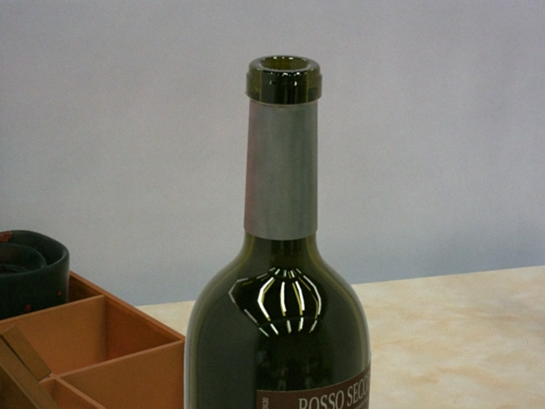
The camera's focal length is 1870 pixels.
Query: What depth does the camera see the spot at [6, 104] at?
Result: 1.20 m.
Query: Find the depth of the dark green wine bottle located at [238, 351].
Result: 0.72 m.
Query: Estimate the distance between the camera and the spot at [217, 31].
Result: 1.22 m.
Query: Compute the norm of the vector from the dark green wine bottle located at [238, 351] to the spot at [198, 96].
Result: 0.53 m.
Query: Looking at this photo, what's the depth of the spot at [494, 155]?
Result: 1.32 m.
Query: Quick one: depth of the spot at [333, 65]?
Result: 1.26 m.
